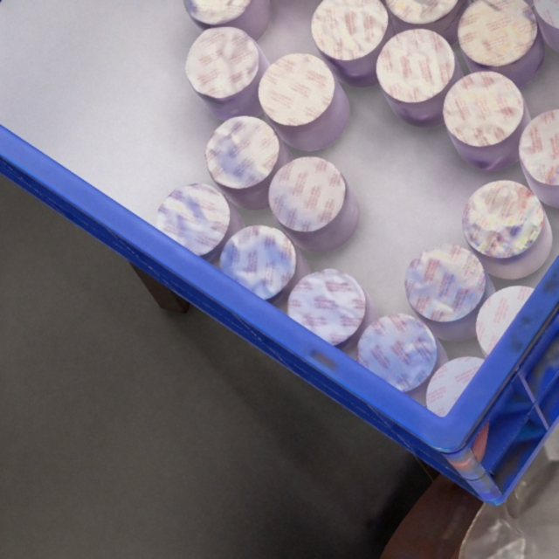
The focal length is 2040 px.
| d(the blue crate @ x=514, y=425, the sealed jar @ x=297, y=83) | 1.1 feet |
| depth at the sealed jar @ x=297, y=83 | 5.3 feet |
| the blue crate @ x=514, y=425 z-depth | 4.8 feet |
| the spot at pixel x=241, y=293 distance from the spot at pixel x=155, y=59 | 1.2 feet |
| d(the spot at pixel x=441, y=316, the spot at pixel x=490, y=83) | 0.6 feet |
